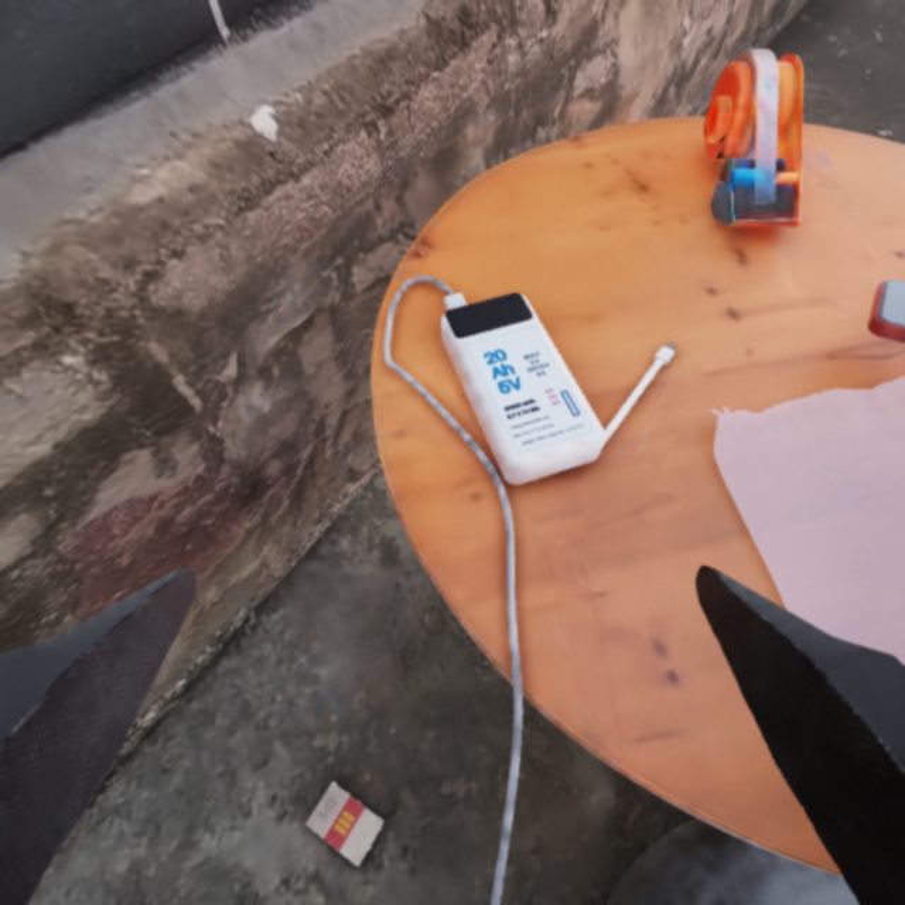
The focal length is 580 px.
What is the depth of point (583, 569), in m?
0.36
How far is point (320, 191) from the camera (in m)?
0.64
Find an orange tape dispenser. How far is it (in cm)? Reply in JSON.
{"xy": [762, 91], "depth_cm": 49.1}
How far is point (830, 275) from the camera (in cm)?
49.4
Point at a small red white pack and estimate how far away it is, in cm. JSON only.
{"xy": [344, 823], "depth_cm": 76.0}
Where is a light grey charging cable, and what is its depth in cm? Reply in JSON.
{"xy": [512, 637], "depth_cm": 33.3}
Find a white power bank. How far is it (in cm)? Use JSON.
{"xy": [532, 403], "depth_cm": 39.0}
